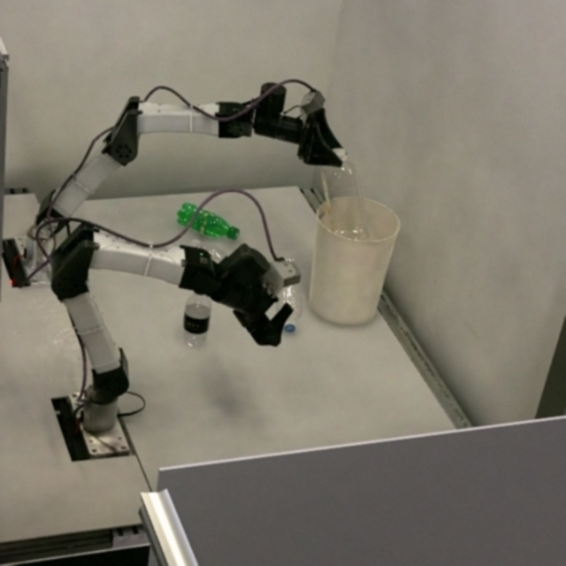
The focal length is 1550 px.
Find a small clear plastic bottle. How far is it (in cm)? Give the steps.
Position in the image: (192, 316)
Endpoints: (183, 318), (209, 322)
Size in pixels = √((209 - 183)² + (322 - 318)²) = 26 px
True size ≈ 5.9 cm
Depth = focal length · true size / size in pixels = 1550 · 5.9 / 26 = 351.7 cm
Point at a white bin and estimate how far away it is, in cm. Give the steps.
Position in the image: (346, 261)
Endpoints: (313, 258), (389, 265)
Size in pixels = √((389 - 313)² + (265 - 258)²) = 76 px
True size ≈ 17.5 cm
Depth = focal length · true size / size in pixels = 1550 · 17.5 / 76 = 356.9 cm
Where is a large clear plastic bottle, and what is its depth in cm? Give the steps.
Position in the image: (350, 207)
Endpoints: (326, 202), (363, 196)
Size in pixels = √((363 - 326)² + (202 - 196)²) = 37 px
True size ≈ 8.5 cm
Depth = focal length · true size / size in pixels = 1550 · 8.5 / 37 = 356.1 cm
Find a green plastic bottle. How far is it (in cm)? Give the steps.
Position in the image: (203, 221)
Endpoints: (207, 236), (216, 215)
Size in pixels = √((216 - 207)² + (236 - 215)²) = 23 px
True size ≈ 5.8 cm
Depth = focal length · true size / size in pixels = 1550 · 5.8 / 23 = 390.9 cm
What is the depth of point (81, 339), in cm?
303.7
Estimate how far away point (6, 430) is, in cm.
313.3
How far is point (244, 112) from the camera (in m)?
3.31
